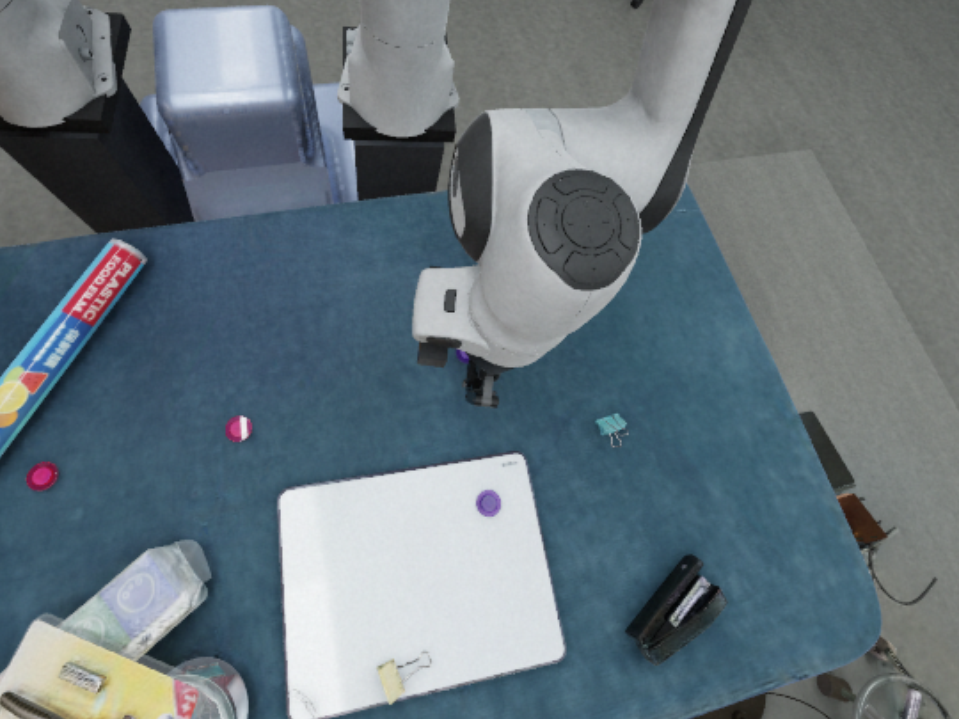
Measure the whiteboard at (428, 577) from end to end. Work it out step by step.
Real size ≈ 29.8 cm
Edge pixels: (282, 608), (546, 553)
Size in pixels = sqrt((546 - 282)^2 + (608 - 553)^2) = 270 px
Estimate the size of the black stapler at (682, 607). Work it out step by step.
Real size ≈ 11.1 cm
Edge pixels: (643, 656), (705, 580)
Size in pixels = sqrt((705 - 643)^2 + (656 - 580)^2) = 98 px
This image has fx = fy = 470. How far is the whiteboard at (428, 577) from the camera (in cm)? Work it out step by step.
Distance = focal length * real size / size in pixels = 470 * 29.8 / 270 = 51.9 cm
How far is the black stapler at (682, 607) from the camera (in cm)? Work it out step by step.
Distance = focal length * real size / size in pixels = 470 * 11.1 / 98 = 53.2 cm
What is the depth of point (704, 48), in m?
0.276
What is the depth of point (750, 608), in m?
0.559
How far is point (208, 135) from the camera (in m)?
0.726
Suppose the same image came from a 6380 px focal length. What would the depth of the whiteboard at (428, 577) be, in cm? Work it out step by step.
Distance = focal length * real size / size in pixels = 6380 * 29.8 / 270 = 704.2 cm
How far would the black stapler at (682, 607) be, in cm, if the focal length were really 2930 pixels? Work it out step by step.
Distance = focal length * real size / size in pixels = 2930 * 11.1 / 98 = 331.9 cm
